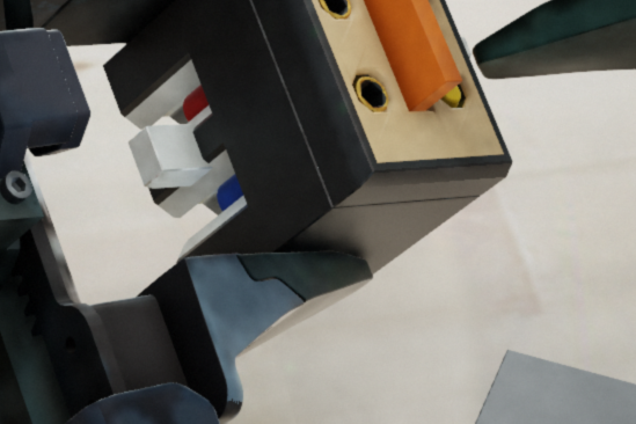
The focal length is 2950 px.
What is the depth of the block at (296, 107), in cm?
57.0
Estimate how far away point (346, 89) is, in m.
0.548
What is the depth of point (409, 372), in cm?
62.1
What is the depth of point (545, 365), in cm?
52.8
